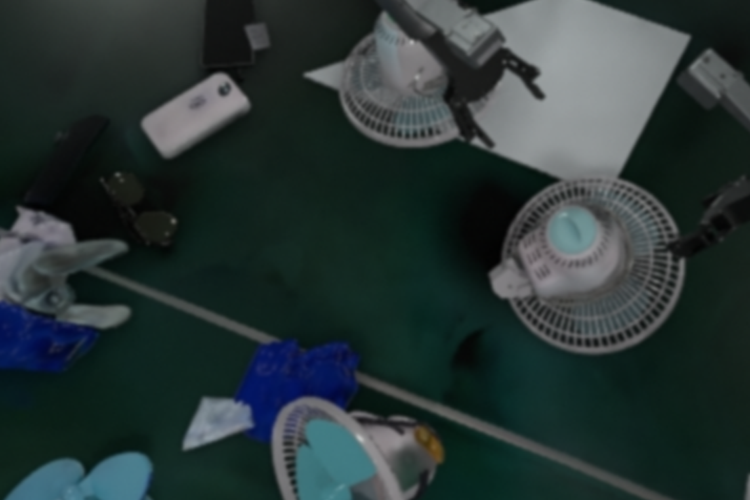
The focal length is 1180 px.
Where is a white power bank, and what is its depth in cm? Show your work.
Pixel: (210, 111)
Opposite edges: (152, 141), (238, 89)
Size in the image = √((238 − 152)² + (141 − 89)²) = 100 px
Real size ≈ 13.4 cm
Distance = focal length × real size / size in the image = 1180 × 13.4 / 100 = 158.1 cm
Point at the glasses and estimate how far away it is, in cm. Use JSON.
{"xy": [155, 228], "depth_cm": 152.4}
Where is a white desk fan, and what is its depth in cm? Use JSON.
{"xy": [563, 243], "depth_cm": 129.4}
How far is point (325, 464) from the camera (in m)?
1.267
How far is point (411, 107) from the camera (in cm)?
148.4
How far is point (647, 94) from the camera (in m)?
1.511
